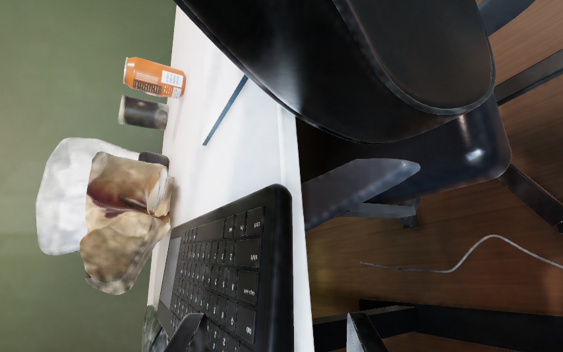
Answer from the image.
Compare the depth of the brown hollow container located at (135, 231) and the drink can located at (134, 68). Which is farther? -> The drink can.
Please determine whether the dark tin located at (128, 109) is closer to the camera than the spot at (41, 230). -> No.
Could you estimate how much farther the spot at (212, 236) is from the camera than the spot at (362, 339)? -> 16.3 cm.
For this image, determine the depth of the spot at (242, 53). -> 13.2 cm.
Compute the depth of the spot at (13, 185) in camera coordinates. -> 117.9 cm.
